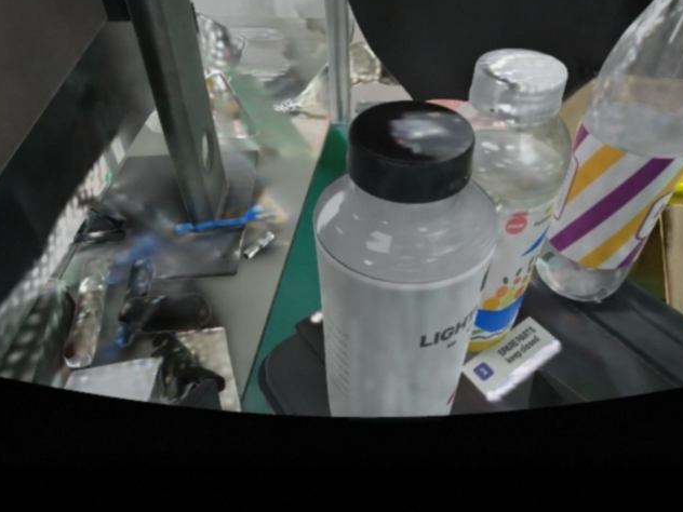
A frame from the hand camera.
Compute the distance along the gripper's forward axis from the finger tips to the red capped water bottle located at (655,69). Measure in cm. 13.8 cm
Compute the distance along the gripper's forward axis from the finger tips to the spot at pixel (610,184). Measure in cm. 15.0 cm
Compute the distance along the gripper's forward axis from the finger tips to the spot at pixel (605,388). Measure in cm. 11.4 cm
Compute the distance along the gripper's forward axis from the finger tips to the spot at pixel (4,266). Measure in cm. 21.4 cm
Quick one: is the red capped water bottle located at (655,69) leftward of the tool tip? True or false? false
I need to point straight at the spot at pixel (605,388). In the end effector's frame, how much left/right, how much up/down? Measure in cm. right: 14.3 cm; down: 11.7 cm
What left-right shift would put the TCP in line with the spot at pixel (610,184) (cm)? right: 13.4 cm
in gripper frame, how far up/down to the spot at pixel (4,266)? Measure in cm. down: 9.1 cm
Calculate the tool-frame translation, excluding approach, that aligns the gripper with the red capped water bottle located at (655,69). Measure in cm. right: 13.6 cm; up: 6.7 cm
